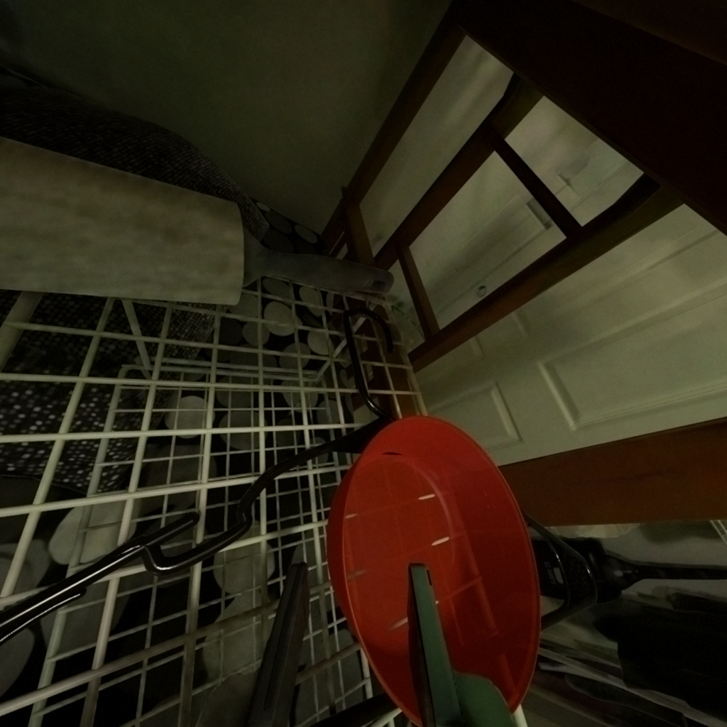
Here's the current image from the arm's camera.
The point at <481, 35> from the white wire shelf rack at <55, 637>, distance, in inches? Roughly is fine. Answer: approximately 41 inches
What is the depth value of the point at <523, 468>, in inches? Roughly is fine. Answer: approximately 13 inches
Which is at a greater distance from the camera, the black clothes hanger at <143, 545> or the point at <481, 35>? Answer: the point at <481, 35>
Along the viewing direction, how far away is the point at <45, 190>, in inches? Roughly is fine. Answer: approximately 4 inches
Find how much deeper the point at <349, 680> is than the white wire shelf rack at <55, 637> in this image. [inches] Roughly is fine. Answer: approximately 7 inches
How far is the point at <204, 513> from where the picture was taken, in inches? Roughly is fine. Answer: approximately 5 inches
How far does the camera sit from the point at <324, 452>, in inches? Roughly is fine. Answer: approximately 6 inches
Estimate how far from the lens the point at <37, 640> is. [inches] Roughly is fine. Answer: approximately 10 inches
